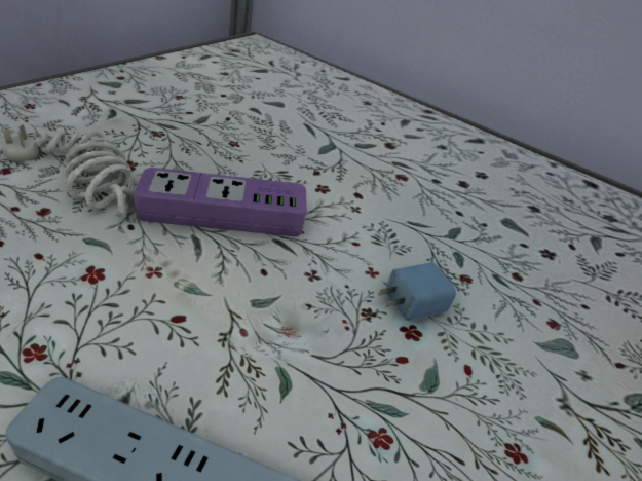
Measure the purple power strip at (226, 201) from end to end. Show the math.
Physical span ~ 16.7 cm
Opposite edges: (125, 191), (306, 210)
Span in pixels = sqrt((306 - 125)**2 + (210 - 191)**2) = 182 px
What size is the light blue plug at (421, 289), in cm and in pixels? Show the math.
Physical span ~ 5.1 cm
Opposite edges: (389, 297), (451, 283)
Span in pixels = sqrt((451 - 389)**2 + (297 - 283)**2) = 64 px
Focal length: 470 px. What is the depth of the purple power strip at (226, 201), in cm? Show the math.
Distance from the camera = focal length * physical span / span in pixels = 470 * 16.7 / 182 = 43.1 cm
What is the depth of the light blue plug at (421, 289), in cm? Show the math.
Distance from the camera = focal length * physical span / span in pixels = 470 * 5.1 / 64 = 37.5 cm
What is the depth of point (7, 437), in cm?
24.2
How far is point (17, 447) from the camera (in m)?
0.241
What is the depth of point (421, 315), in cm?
36.9
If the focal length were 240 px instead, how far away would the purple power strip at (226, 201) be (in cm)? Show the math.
Distance from the camera = focal length * physical span / span in pixels = 240 * 16.7 / 182 = 22.0 cm
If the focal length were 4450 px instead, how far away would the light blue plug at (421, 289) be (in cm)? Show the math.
Distance from the camera = focal length * physical span / span in pixels = 4450 * 5.1 / 64 = 354.6 cm
